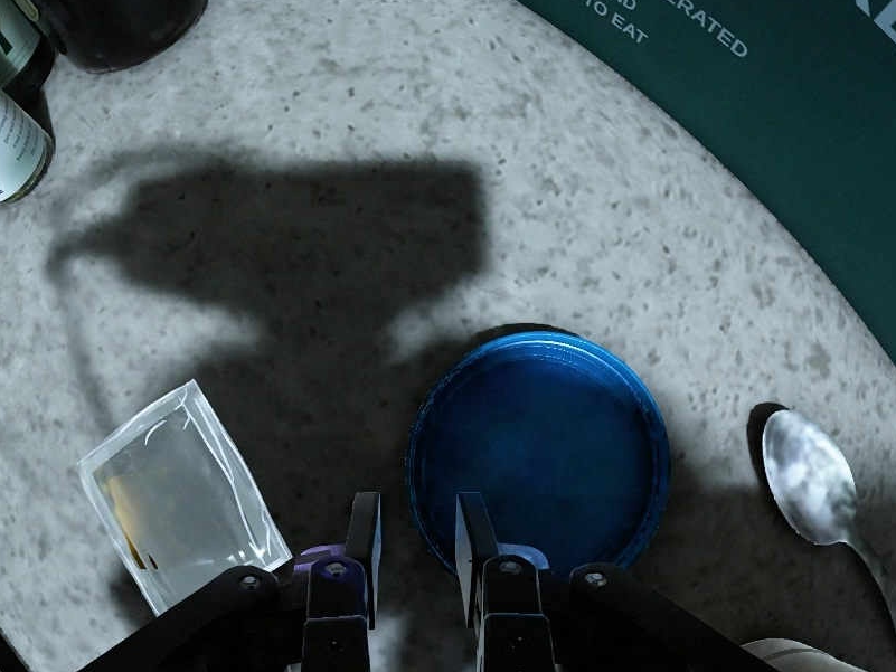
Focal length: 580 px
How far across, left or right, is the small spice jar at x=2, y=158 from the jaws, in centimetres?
Probably 17.7 centimetres to the left.
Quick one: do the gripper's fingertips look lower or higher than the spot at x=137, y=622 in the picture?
The gripper's fingertips are higher in the picture.
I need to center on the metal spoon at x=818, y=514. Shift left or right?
Looks like right.
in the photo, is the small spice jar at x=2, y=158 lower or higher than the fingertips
The small spice jar at x=2, y=158 is higher in the photo.
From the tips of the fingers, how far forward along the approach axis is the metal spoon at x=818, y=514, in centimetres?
Something like 2.4 centimetres.
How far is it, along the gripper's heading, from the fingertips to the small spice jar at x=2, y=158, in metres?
The small spice jar at x=2, y=158 is 0.063 metres ahead.
